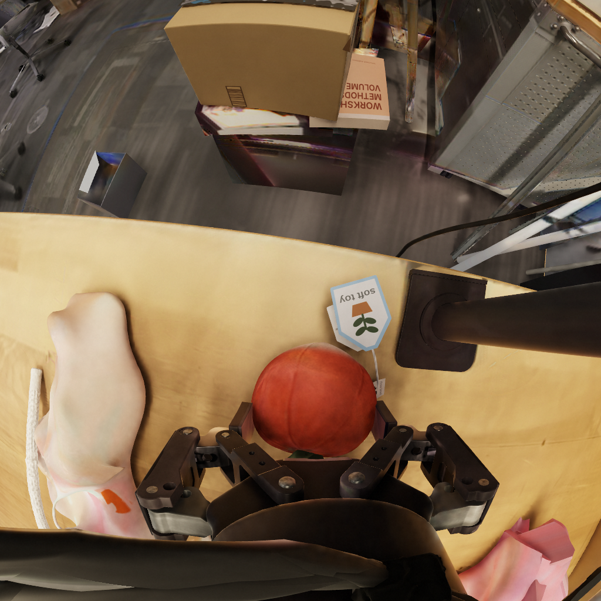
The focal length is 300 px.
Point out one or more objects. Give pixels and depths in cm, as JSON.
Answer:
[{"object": "white rope", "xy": [36, 376], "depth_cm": 21.5}, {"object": "red plush toy", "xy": [323, 411], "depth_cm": 15.5}]

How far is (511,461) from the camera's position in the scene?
21.4 cm

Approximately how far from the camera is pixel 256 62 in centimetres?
42.7

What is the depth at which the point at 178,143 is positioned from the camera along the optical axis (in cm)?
116.7

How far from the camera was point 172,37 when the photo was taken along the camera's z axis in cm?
36.3

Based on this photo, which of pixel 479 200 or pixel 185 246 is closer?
pixel 185 246

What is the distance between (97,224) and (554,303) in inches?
13.32

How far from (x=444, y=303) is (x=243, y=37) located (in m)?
0.52

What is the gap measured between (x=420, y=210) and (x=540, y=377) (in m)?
1.05

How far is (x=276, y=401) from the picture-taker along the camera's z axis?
0.534 feet

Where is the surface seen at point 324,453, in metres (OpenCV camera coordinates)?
(0.015, 0.093, 0.165)

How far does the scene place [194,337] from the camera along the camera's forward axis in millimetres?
227

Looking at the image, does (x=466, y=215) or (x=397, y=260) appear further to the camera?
(x=466, y=215)

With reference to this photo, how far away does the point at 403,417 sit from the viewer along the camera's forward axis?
0.22 meters

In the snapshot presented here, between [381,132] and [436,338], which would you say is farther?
[381,132]

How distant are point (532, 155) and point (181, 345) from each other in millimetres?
1065

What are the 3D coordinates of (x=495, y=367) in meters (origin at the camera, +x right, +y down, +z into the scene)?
(0.171, 0.059, 0.221)

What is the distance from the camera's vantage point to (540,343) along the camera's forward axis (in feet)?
0.32
